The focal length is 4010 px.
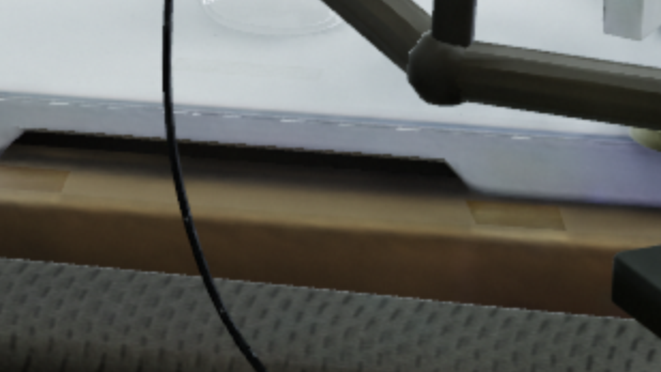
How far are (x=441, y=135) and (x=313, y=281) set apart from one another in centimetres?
9.8

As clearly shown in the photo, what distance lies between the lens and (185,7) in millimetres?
2160

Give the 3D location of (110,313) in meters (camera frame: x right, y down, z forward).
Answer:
(-0.105, 0.061, 1.922)

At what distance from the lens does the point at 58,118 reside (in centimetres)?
204.2

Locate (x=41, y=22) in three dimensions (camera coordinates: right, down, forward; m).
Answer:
(-0.153, -0.087, 2.132)

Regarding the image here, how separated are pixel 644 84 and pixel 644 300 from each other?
45.2cm

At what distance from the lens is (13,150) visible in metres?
2.070

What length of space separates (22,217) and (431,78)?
77.7 cm

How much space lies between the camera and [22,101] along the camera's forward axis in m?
2.041

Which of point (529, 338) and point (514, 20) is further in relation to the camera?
point (514, 20)

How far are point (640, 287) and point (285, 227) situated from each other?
344mm

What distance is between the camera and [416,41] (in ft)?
4.189

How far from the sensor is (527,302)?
78.83 inches

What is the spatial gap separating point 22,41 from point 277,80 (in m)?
0.142

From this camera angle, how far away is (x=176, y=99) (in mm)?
2035

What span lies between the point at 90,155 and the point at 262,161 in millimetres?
88

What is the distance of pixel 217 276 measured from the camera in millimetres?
2018

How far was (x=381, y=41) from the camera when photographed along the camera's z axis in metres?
1.291

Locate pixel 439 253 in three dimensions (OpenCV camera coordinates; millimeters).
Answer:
(54, 34, 1998)
